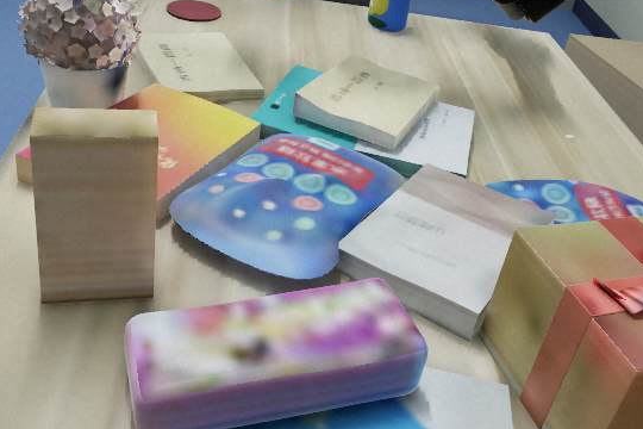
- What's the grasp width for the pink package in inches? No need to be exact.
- Looks like 4 inches.
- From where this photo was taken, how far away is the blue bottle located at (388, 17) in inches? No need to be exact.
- 50 inches.
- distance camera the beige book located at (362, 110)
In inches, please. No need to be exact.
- Estimated at 35 inches.
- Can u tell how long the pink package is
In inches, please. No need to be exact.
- Looks like 8 inches.
